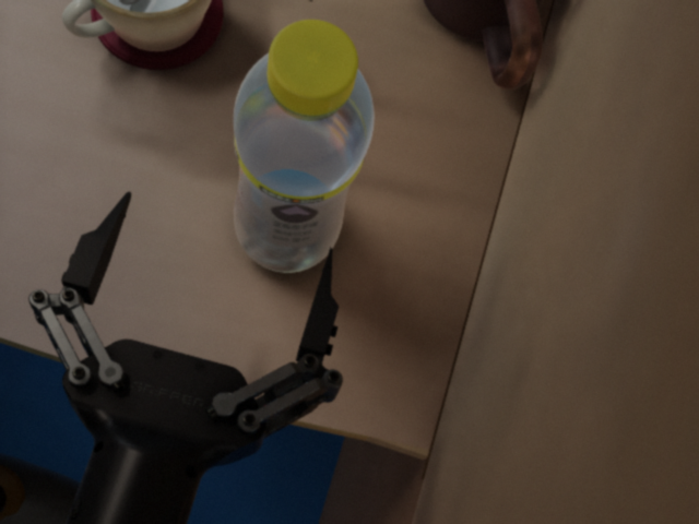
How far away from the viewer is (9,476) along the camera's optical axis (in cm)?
100.0

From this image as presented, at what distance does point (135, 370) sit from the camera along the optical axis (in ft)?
1.37

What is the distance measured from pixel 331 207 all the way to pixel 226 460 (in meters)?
0.16

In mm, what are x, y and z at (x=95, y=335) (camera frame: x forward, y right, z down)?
(415, -114, 33)

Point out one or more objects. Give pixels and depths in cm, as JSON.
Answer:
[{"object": "clear bottle", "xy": [285, 146], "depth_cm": 43.4}]

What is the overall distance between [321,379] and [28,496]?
2.280 feet

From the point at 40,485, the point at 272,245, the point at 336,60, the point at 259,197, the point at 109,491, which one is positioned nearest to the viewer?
the point at 109,491

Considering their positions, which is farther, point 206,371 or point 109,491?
point 206,371

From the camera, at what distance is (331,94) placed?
40.3 centimetres

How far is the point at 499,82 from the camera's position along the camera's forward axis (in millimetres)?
640

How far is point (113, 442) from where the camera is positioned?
1.290 ft

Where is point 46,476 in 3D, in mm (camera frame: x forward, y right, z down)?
(1039, -340, 241)

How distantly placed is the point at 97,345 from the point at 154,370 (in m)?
0.03

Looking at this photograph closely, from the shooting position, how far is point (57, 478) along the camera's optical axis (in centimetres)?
104.7

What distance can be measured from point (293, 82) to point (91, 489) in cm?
19.3

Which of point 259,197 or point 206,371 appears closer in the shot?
point 206,371

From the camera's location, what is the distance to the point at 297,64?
1.329 ft

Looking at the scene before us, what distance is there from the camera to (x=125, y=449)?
1.278 ft
